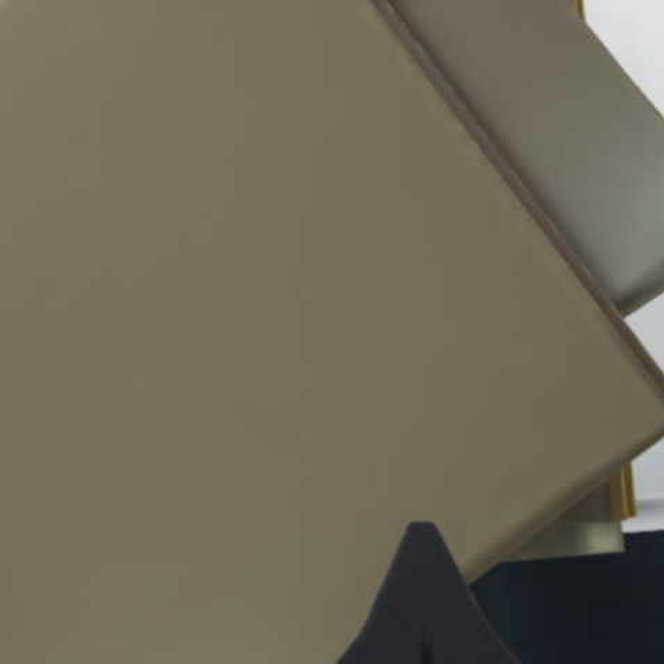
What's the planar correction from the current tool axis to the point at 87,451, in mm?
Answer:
left: 133; down: 69
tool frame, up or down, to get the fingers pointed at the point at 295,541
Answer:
down
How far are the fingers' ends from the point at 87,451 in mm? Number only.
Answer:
192
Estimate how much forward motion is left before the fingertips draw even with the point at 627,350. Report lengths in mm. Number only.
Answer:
133
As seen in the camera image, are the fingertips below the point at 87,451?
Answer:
yes
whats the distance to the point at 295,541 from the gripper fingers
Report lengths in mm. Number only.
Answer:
143
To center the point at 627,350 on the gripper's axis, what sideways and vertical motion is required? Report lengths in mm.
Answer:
right: 84; down: 30
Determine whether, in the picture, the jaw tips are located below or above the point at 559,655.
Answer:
above
